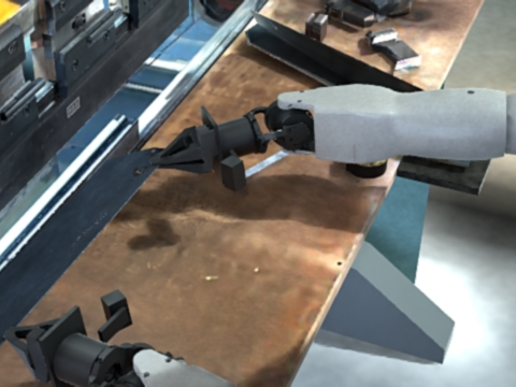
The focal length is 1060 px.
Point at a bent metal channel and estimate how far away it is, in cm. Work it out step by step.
Location: (306, 55)
Endpoints: (321, 83), (337, 49)
Span in the image = √((337 - 321)² + (83 - 49)²) = 38 px
Physical span ≈ 6.8 cm
Distance from the camera = focal length × physical span / span in the image = 1060 × 6.8 / 38 = 189.7 cm
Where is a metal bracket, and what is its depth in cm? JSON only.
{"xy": [386, 38], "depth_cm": 197.7}
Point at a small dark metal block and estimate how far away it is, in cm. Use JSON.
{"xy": [312, 27], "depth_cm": 200.0}
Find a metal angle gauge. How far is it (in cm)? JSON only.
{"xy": [281, 154], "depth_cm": 170.7}
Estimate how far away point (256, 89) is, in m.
1.877
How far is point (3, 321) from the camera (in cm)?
129.4
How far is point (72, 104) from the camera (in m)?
1.530
